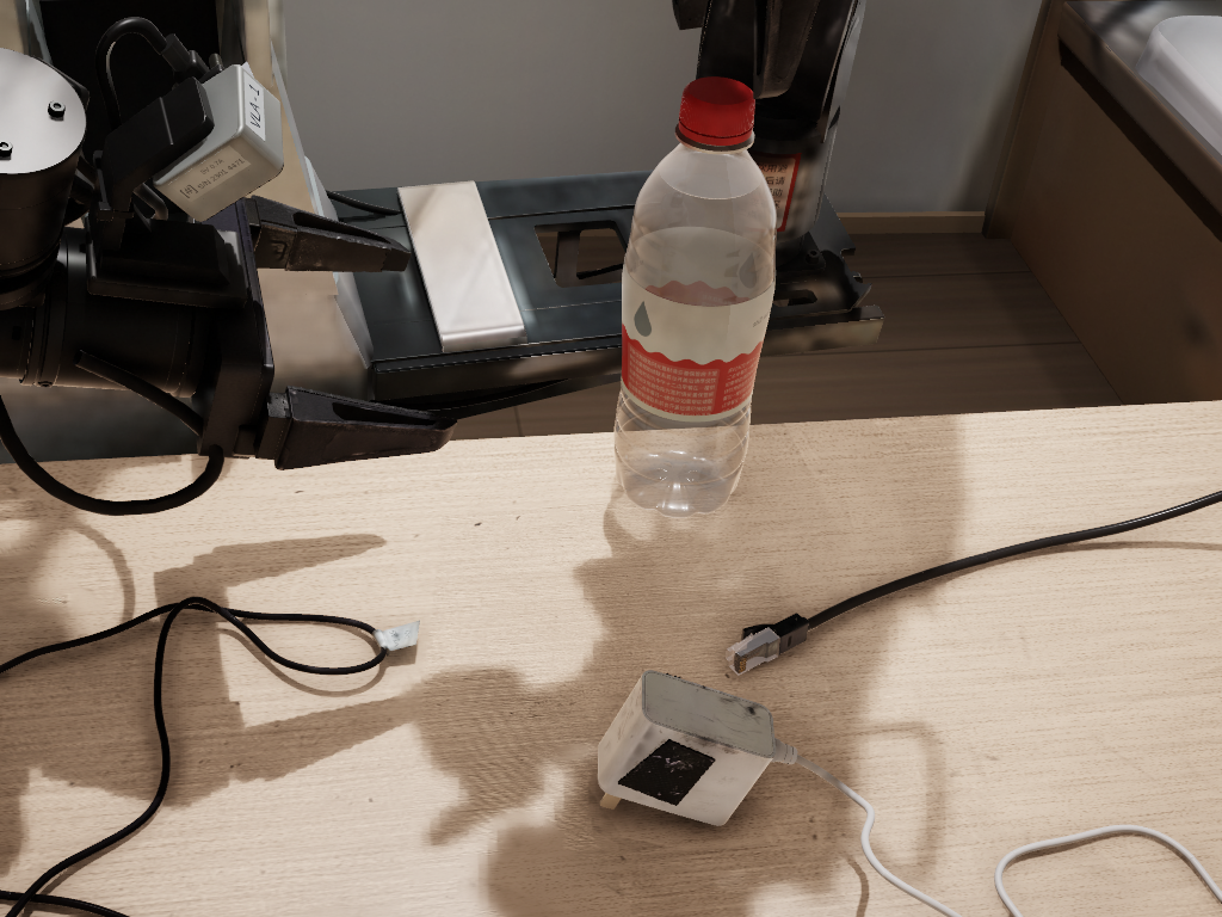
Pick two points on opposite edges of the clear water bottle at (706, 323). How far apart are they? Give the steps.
Physical size: about 6.4 cm
Edge pixels: (621, 314), (766, 330)
Size in the image = sqrt((766 - 621)^2 + (330 - 314)^2) = 146 px
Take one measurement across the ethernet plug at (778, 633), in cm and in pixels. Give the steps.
Physical size: about 4.1 cm
Edge pixels: (726, 658), (807, 620)
Size in the image = sqrt((807 - 726)^2 + (658 - 620)^2) = 89 px
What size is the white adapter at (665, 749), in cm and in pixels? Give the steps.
Physical size: about 5.9 cm
Edge pixels: (607, 730), (756, 780)
Size in the image = sqrt((756 - 607)^2 + (780 - 730)^2) = 157 px
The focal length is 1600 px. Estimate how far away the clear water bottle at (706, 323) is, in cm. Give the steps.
Depth = focal length * physical size / size in the image = 1600 * 6.4 / 146 = 70.1 cm
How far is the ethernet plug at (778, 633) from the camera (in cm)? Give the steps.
Depth = focal length * physical size / size in the image = 1600 * 4.1 / 89 = 73.7 cm
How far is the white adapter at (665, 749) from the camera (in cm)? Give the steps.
Depth = focal length * physical size / size in the image = 1600 * 5.9 / 157 = 60.1 cm
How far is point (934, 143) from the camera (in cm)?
243.2
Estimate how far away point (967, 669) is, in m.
0.693
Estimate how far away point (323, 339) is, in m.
0.820
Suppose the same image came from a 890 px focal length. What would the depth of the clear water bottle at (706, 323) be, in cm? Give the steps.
Depth = focal length * physical size / size in the image = 890 * 6.4 / 146 = 39.0 cm
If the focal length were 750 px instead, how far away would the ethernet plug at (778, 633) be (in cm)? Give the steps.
Depth = focal length * physical size / size in the image = 750 * 4.1 / 89 = 34.6 cm
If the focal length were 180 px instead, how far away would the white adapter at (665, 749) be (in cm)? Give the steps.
Depth = focal length * physical size / size in the image = 180 * 5.9 / 157 = 6.8 cm
